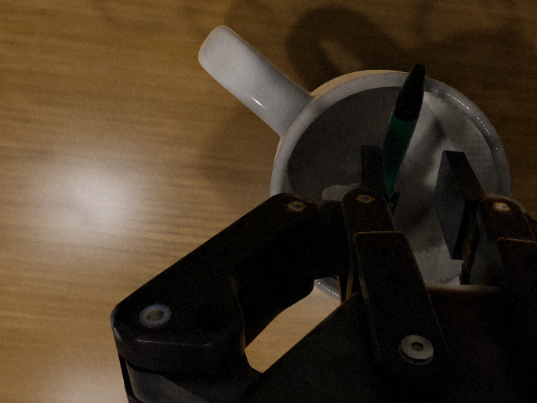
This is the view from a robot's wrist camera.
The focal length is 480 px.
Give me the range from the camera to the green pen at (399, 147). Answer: The green pen at (399, 147) sits about 18cm away.
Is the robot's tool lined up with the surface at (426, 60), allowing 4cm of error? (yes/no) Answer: yes
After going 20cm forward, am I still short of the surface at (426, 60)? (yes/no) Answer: no
